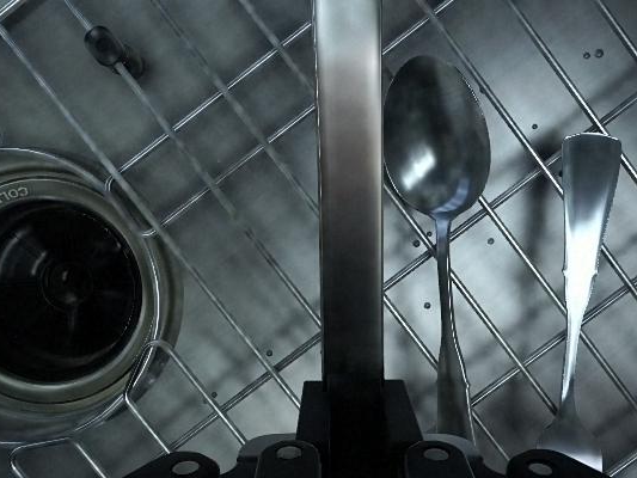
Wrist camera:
What's the depth to the sink grid at (105, 53)? Answer: ~21.0cm.
distance from the point at (540, 11) to the sink grid at (105, 53)? Answer: ~18.1cm.
Along the optical axis, what's the offset from the point at (322, 448) to the silver utensil at (582, 216)? Answer: ~9.8cm.
Report the depth difference of the point at (179, 74) with respect to the point at (475, 452). Answer: ~12.8cm.
